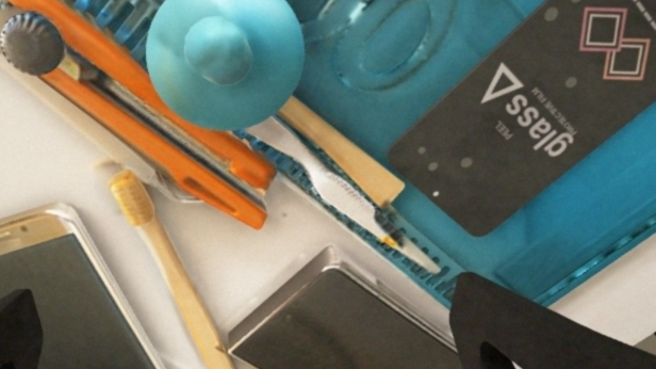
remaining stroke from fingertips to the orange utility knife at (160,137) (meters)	0.115
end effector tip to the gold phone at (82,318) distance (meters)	0.176
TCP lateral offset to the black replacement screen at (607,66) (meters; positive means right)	0.150
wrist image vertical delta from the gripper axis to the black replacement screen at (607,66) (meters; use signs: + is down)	-0.014
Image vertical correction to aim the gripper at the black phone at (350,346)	down
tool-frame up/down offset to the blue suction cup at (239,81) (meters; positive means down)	-0.019
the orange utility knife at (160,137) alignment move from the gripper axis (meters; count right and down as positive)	(-0.032, 0.012)
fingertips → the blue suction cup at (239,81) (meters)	0.094
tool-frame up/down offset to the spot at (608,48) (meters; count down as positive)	-0.021
